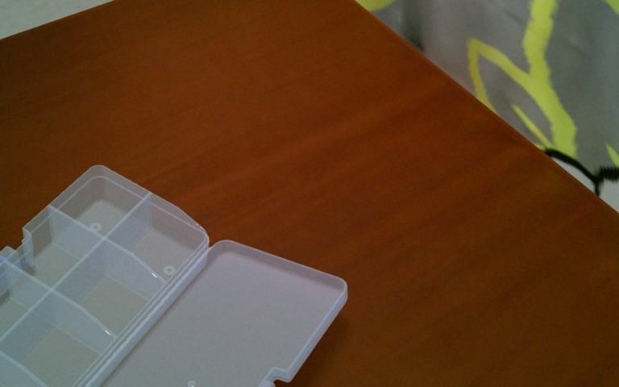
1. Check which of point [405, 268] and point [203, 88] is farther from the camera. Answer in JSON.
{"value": "point [203, 88]"}
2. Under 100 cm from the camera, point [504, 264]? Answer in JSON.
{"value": true}
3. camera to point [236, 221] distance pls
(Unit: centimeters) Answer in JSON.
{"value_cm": 43.1}
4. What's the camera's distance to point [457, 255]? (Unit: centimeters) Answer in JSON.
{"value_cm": 43.6}
